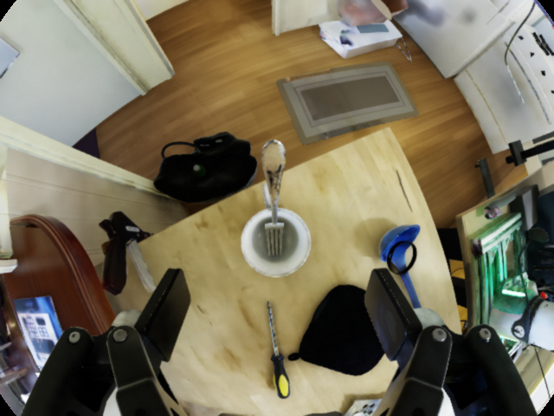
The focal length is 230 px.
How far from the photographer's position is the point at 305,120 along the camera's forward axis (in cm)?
133.5

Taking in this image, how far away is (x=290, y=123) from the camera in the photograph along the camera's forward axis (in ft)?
4.387

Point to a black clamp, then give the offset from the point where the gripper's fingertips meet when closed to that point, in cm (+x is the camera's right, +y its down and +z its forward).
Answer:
(123, 228), offset (-26.3, 0.4, 22.2)

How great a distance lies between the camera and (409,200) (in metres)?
0.373

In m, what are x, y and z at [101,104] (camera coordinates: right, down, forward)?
(-1.247, -0.736, 1.184)

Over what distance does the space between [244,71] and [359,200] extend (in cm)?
140.2

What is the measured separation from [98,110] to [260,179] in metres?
1.326

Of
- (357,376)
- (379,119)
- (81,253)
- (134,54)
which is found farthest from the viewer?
(379,119)

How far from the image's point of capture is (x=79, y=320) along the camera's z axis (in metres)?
0.195

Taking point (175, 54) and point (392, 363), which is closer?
point (392, 363)

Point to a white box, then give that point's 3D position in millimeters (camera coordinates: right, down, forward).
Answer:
(335, 31), at (419, -1262, 1272)

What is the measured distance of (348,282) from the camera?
0.360 meters

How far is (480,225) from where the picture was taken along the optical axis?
0.444 m

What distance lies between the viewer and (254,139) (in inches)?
52.19

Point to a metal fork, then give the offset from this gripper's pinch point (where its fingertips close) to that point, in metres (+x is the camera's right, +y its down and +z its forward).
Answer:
(272,152), offset (-0.005, -0.080, 0.089)

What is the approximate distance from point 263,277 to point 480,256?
0.529 metres

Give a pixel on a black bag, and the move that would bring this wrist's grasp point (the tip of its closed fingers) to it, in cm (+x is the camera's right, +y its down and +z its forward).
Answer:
[225,171], offset (-24.4, -20.5, 95.0)

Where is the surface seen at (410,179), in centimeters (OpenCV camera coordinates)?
(24.9, -5.2, 37.7)

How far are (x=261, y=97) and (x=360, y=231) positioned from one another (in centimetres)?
125.6

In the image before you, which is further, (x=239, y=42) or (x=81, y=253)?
(x=239, y=42)

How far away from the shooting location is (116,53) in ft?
2.941
